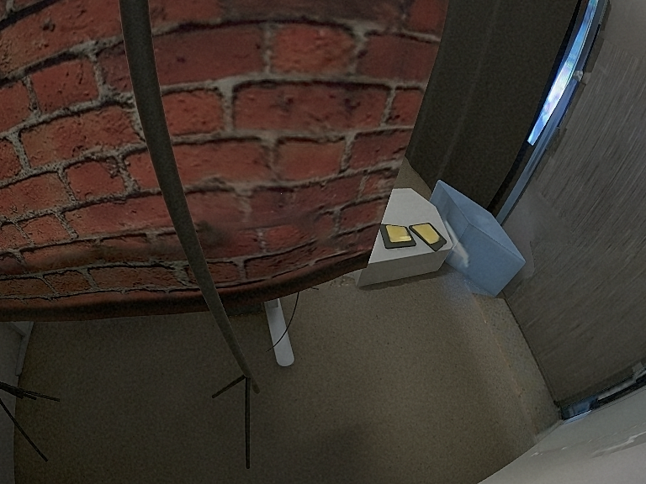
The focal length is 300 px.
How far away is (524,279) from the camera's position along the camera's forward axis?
4.260 ft

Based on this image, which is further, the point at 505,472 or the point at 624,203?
the point at 505,472

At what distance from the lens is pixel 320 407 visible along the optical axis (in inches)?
40.89

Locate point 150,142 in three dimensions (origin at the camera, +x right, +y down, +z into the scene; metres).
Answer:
(-0.156, -0.090, 0.227)

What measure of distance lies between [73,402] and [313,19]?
5.144 feet

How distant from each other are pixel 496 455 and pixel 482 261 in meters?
0.96

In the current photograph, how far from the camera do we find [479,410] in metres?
1.04

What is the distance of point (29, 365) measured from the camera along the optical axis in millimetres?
883

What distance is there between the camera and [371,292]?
4.635 ft

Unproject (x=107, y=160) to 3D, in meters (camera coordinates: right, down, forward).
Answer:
(-0.276, -0.105, 0.301)

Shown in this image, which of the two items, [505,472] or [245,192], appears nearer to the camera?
[245,192]

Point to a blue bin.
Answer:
[479,251]

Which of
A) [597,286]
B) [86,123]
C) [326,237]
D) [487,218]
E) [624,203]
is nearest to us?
[86,123]

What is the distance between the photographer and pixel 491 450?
906 millimetres

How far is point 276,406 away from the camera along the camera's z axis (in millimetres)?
1024

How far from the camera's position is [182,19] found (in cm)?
21.3

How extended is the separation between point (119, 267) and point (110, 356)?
98.2 cm

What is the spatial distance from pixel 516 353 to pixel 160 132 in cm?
164.4
